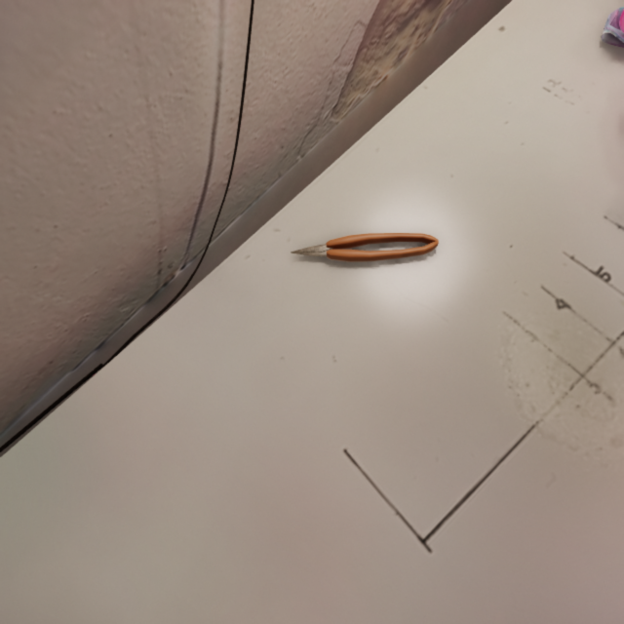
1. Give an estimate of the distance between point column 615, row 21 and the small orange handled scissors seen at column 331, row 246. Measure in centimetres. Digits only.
28.8
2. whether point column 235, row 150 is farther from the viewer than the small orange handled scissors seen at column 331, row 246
no
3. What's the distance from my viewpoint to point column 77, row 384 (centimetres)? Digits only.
28.6
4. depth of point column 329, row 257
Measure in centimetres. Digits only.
26.3
